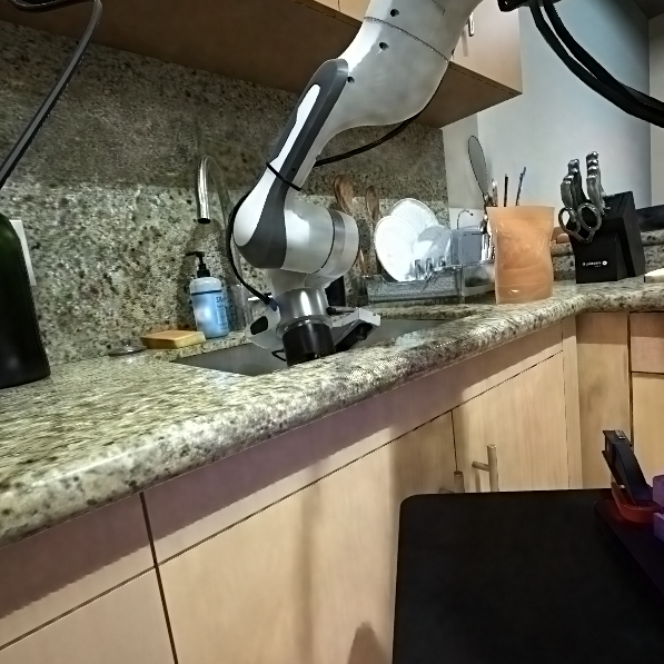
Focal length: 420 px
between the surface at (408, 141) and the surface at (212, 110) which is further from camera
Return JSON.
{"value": "surface at (408, 141)"}
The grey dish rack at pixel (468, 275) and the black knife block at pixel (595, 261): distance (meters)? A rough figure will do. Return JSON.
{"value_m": 0.39}
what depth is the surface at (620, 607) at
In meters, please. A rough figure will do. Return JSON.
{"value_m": 0.24}
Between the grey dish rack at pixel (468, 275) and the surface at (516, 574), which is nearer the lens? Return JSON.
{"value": "surface at (516, 574)"}
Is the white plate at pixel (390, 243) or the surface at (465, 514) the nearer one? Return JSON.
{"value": "surface at (465, 514)"}
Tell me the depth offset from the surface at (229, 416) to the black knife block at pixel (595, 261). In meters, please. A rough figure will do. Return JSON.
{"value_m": 0.72}
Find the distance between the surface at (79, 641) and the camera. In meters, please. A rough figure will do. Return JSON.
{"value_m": 0.29}
